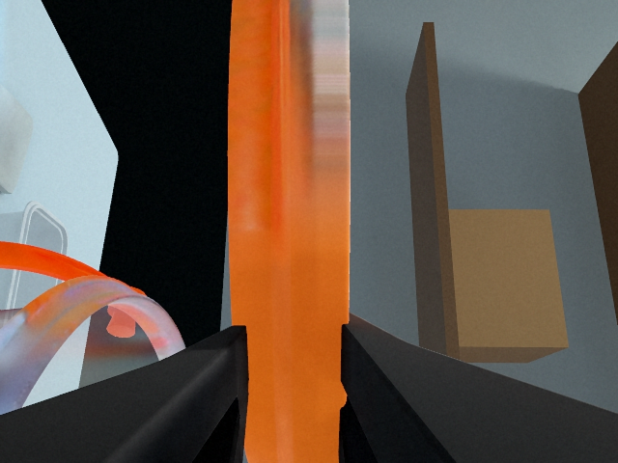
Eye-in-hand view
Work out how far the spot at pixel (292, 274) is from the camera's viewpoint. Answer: 91 millimetres
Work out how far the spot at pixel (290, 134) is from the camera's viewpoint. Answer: 90 millimetres
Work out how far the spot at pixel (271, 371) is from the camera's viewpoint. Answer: 111 millimetres
